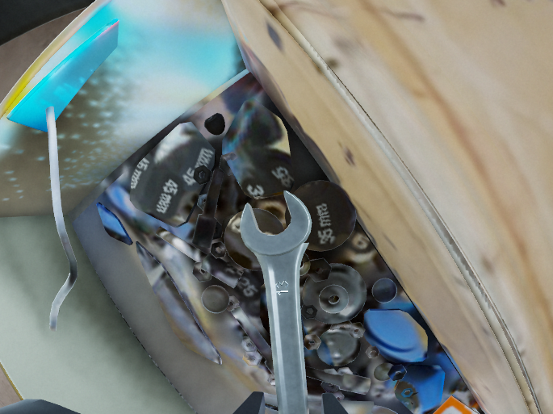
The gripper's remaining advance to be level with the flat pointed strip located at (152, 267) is 6.6 cm.
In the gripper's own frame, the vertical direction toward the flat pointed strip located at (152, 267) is up.
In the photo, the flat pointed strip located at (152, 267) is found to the left of the gripper.
